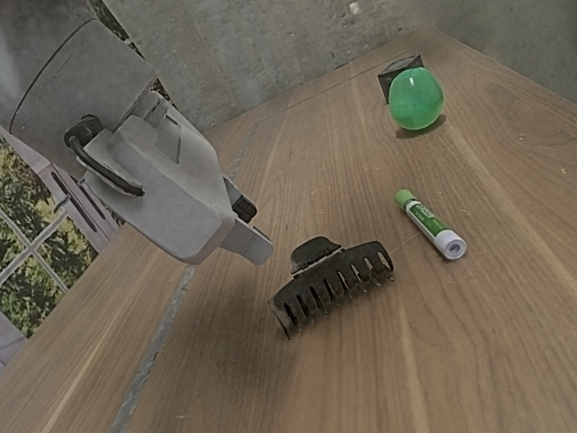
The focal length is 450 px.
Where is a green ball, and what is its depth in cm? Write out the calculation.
Location: (425, 91)
Edges: (401, 72), (427, 125)
Span in the image = √((427 − 401)² + (125 − 72)²) = 59 px
Real span ≈ 7.9 cm
Depth = focal length × real span / span in the image = 450 × 7.9 / 59 = 60.3 cm
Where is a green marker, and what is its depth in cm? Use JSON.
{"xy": [437, 236], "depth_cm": 36.0}
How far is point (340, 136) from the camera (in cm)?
74.5
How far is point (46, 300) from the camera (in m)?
0.70
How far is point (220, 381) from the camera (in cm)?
36.4
